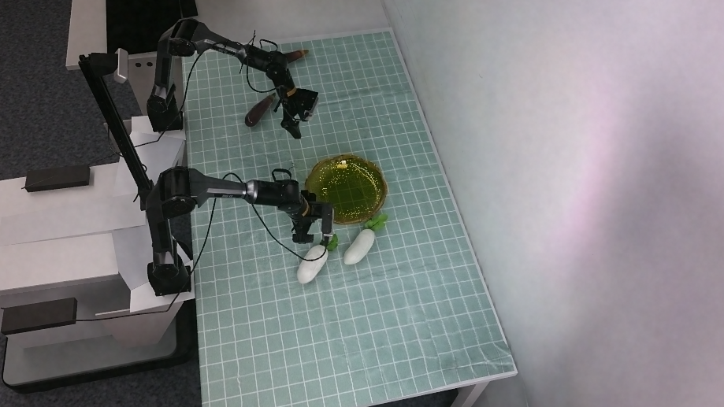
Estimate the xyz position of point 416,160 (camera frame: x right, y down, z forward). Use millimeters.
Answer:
(177, -138, 1870)

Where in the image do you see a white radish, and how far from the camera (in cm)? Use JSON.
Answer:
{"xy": [351, 252], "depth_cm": 161.2}

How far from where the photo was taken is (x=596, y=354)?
3.610 ft

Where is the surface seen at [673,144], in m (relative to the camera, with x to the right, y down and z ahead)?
(0.438, -0.083, 0.807)

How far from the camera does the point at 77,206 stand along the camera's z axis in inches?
69.66

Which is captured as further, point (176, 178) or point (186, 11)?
point (186, 11)

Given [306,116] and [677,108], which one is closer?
[677,108]

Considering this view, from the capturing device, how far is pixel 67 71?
3080 millimetres

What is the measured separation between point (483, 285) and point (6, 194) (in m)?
1.480

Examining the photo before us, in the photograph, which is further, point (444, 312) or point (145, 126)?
point (145, 126)

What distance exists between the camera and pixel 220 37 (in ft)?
5.188

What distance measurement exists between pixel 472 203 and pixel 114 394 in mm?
1510

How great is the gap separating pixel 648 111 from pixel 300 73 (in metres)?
1.425

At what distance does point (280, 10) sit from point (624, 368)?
1.857 m

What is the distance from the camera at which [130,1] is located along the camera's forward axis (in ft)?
7.497

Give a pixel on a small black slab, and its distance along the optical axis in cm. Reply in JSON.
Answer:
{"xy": [187, 5], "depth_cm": 229.5}

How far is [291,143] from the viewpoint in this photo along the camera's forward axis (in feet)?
6.197

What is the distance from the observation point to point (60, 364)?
2.068 metres

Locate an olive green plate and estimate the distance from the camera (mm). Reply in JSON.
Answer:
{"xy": [346, 174], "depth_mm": 1803}

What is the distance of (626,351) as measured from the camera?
999mm
